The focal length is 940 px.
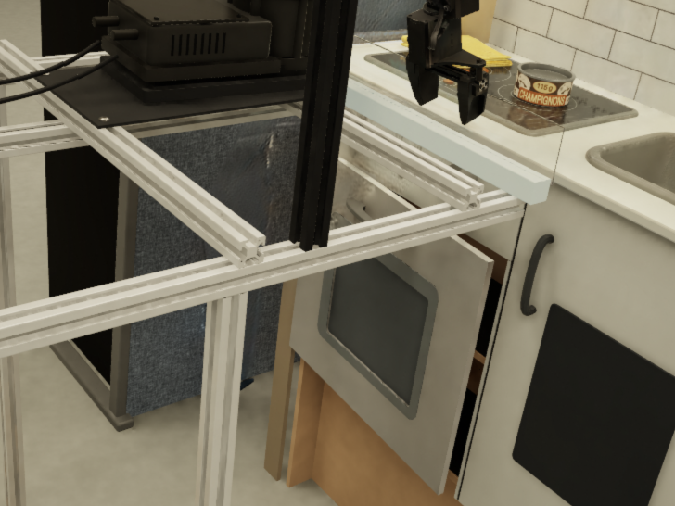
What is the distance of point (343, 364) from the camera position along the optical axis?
1223 millimetres

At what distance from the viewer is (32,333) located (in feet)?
1.778

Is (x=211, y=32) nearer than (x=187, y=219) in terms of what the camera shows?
No

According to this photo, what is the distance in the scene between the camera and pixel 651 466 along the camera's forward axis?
875 mm

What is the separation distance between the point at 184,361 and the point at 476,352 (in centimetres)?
65.3

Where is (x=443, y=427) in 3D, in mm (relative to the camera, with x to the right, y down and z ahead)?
(120, 198, 1065)

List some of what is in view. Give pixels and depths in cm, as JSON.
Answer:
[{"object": "can", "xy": [553, 94], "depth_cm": 104.2}, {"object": "oven door", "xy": [371, 324], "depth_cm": 115.6}]

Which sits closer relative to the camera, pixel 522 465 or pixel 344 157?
pixel 522 465

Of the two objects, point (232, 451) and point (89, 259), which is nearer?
point (232, 451)

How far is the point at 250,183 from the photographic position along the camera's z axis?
1445 mm

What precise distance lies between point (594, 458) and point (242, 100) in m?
0.488

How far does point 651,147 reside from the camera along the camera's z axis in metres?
0.992

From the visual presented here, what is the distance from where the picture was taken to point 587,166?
90.8 cm

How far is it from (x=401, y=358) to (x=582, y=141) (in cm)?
33.3

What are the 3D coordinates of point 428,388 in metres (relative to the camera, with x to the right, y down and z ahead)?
(0.105, 0.156, 1.076)

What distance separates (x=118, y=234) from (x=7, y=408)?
0.349m

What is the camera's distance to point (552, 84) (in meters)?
1.036

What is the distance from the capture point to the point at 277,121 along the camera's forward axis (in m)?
1.414
